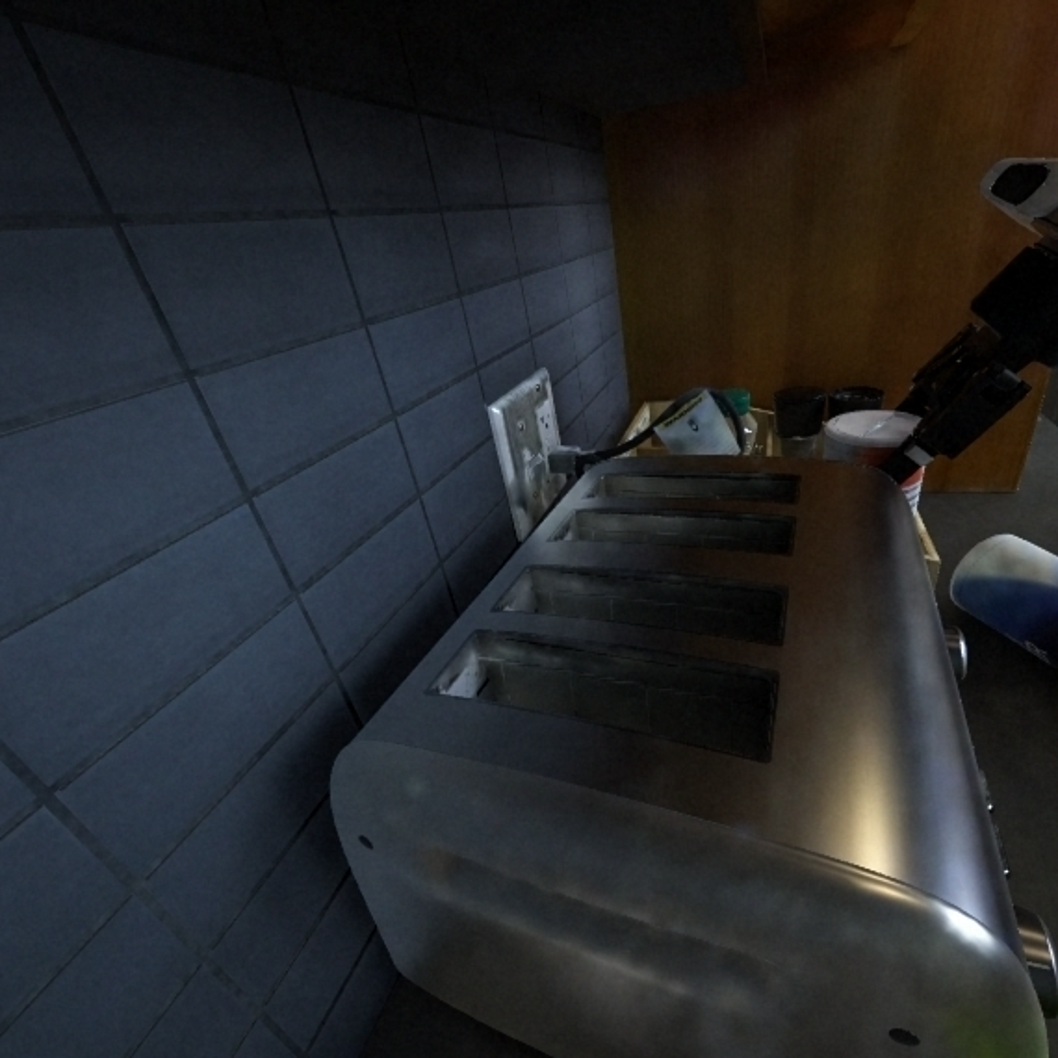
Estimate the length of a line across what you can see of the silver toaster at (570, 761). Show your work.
True size ≈ 22.1 cm
Edge pixels: (334, 761), (975, 761)
Apparent size = 975 - 334 = 641 px
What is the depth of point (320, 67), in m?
0.240
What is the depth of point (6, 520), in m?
0.146
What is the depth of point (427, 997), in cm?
30.4
